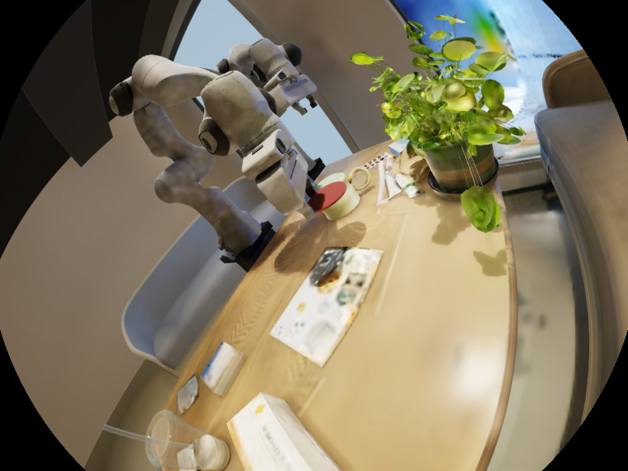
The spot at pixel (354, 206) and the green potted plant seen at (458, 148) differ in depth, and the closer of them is the green potted plant seen at (458, 148).
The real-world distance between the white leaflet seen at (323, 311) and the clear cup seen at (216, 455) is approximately 29.8 cm.
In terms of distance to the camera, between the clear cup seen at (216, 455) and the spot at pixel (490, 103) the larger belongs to the spot at pixel (490, 103).
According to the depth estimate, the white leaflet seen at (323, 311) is 35.4 cm from the camera.
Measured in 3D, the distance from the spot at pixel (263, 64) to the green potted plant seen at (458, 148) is 58.9 cm.
